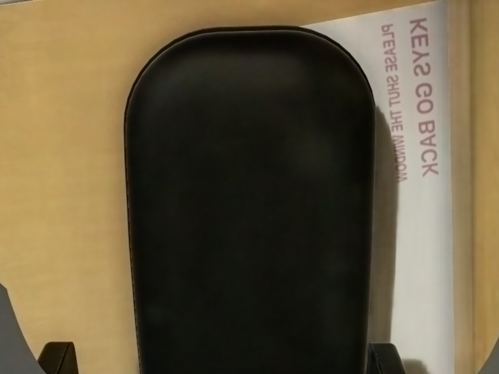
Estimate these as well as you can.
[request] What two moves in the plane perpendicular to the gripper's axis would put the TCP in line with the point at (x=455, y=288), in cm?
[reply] right 6.7cm, up 1.5cm
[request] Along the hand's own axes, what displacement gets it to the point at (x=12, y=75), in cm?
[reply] left 5.9cm, up 7.3cm, forward 3.0cm
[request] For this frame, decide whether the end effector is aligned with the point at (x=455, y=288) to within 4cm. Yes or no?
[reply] no
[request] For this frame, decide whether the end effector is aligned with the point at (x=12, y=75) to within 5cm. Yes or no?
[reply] no
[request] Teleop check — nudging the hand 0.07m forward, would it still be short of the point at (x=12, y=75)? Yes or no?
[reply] no
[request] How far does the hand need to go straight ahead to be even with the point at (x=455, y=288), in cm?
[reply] ~1.2cm
